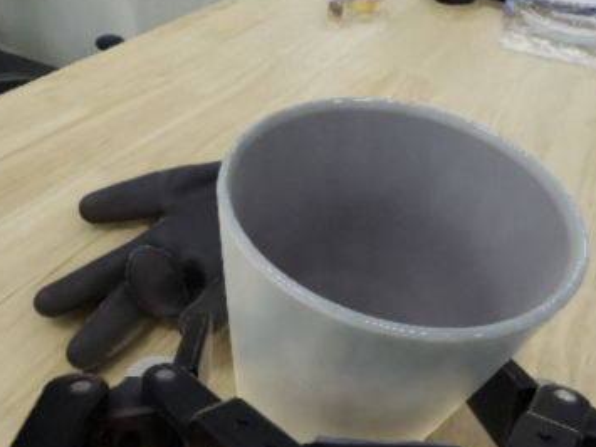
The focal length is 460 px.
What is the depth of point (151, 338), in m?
0.224
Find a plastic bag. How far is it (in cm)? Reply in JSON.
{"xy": [529, 21], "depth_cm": 51.8}
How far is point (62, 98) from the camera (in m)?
0.363
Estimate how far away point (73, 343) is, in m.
0.208
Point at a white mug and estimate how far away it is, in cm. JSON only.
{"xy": [403, 241], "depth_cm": 16.3}
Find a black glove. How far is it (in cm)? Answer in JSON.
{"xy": [148, 266], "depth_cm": 22.0}
